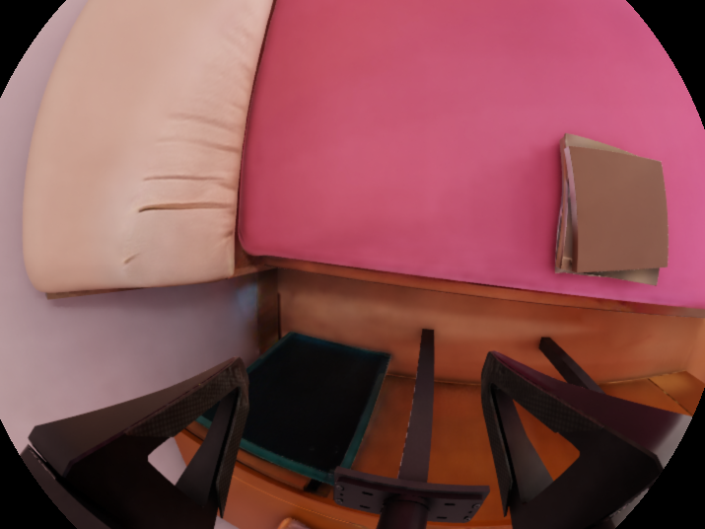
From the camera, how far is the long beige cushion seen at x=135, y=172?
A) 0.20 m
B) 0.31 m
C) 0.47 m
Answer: B)
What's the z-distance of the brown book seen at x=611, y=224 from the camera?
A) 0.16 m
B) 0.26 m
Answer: B)
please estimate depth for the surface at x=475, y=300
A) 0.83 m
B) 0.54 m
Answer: A)
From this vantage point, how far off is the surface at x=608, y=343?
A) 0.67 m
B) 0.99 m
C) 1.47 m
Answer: A)
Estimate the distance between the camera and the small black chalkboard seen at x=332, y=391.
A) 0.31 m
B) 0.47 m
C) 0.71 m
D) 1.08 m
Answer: C)
